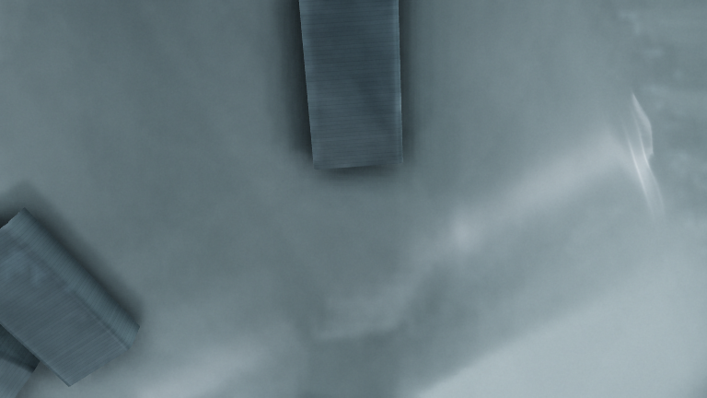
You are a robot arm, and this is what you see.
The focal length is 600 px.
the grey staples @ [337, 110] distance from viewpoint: 8.3 centimetres.
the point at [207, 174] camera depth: 9.1 centimetres.
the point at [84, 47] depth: 8.3 centimetres.
